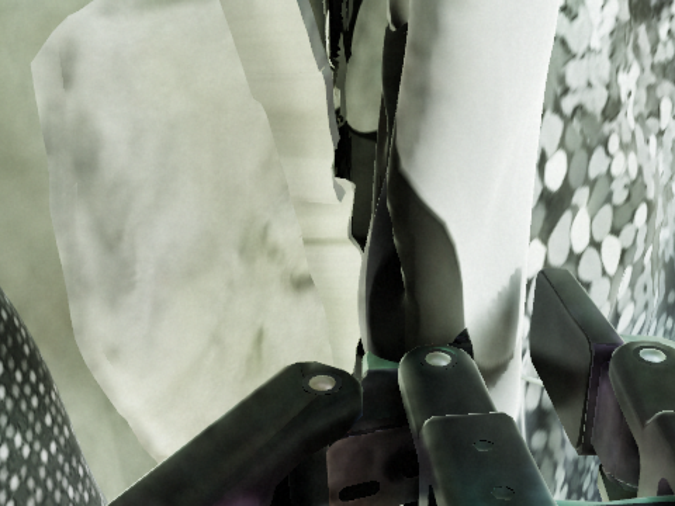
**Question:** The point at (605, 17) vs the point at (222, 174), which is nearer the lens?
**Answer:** the point at (222, 174)

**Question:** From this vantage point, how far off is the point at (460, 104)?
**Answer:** 4.8 inches

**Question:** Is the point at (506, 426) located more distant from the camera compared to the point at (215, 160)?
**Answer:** nope

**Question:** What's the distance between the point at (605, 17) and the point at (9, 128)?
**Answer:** 23.6 inches

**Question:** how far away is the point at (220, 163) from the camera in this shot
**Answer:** 12.3 inches

